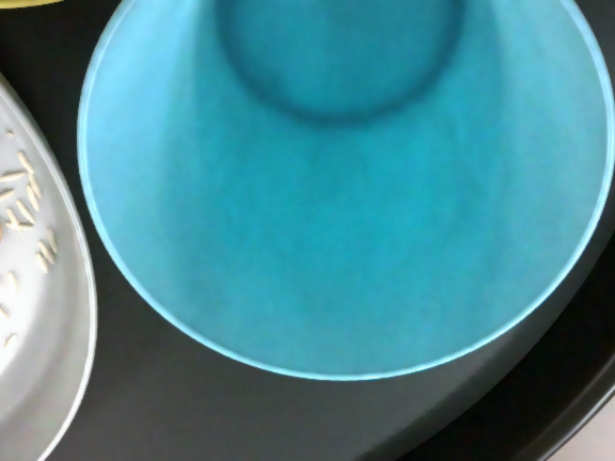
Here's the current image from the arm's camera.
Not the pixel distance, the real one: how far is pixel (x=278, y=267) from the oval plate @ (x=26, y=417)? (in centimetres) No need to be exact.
12 cm.
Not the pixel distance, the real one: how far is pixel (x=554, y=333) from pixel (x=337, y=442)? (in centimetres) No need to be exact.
7 cm.
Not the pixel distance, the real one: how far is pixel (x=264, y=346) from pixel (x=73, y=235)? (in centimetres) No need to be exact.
9 cm.
